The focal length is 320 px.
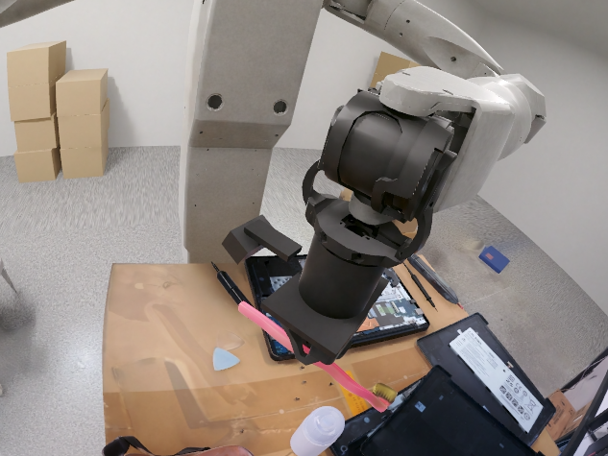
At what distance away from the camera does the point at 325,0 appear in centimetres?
51.1

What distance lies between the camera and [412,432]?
33.9cm

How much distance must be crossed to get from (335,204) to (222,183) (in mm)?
486

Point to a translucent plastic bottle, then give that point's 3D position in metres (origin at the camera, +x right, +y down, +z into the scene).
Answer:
[300,438], at (-0.004, 0.223, 0.284)

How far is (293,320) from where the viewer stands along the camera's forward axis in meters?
0.215

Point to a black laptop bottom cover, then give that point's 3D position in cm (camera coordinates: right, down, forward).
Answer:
[433, 342], at (22.7, 20.0, 49.8)

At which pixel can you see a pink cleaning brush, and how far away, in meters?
(379, 400), 0.263 meters

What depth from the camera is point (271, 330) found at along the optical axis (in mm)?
309

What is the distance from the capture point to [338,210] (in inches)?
8.73

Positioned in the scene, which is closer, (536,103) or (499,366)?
(536,103)

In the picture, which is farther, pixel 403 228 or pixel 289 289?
pixel 403 228

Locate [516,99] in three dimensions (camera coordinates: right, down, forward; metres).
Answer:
(0.229, -0.139, 0.269)

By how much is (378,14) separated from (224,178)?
464 millimetres

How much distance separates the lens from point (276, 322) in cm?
45.1

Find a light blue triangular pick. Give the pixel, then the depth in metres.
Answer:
(222, 357), 0.392 metres

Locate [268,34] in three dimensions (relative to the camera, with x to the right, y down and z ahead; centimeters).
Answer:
(-5.8, -31.7, 44.8)

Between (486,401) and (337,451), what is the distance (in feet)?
0.913

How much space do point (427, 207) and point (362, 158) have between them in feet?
0.153

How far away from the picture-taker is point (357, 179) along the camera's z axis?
17.3 cm

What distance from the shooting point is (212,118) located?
505mm

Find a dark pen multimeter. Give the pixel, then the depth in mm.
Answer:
[430,274], 628 mm

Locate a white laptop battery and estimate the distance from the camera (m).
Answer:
(478,359), 0.474 m

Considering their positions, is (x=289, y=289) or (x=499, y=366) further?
(x=499, y=366)
